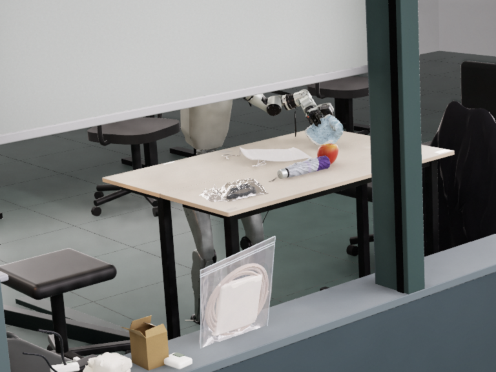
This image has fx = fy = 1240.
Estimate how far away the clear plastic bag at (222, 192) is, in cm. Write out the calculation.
Actual span: about 22.2 cm
Opposite edges: (201, 196), (262, 185)
Apparent span = sqrt((262 - 201)^2 + (196 - 185)^2) = 62 px
Depth = focal length * actual span / apparent span = 1240 * 22.2 / 62 = 444.0 cm
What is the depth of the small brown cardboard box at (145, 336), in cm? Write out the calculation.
Actual span: about 15.9 cm
Opposite edges: (140, 318), (156, 368)
Apparent span = sqrt((156 - 140)^2 + (368 - 318)^2) = 52 px
Depth = focal length * actual span / apparent span = 1240 * 15.9 / 52 = 379.2 cm
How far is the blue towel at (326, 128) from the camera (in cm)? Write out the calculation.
Actual span: about 13.5 cm
Opposite edges: (313, 142), (337, 119)
Apparent span = sqrt((337 - 313)^2 + (142 - 119)^2) = 33 px
Depth = focal length * actual span / apparent span = 1240 * 13.5 / 33 = 507.3 cm
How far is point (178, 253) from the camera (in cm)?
638.8
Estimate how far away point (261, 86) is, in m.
3.986
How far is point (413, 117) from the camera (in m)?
4.181
